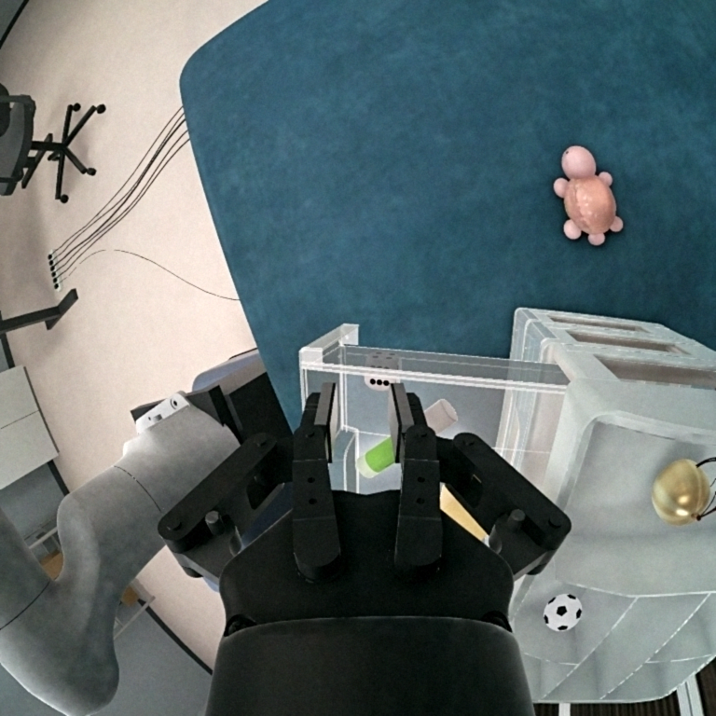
Looking at the small white ball @ <560, 607> and the point at <376, 296>, the one further back is the point at <376, 296>.
Looking at the point at <304, 570> and the point at <505, 74>, the one further back is the point at <505, 74>.
Looking at the green tube @ <382, 450> and the point at <436, 655>, the one further back is the green tube @ <382, 450>.
Looking at the turtle toy @ <597, 219> and the point at <212, 400>, the one further back is the point at <212, 400>.
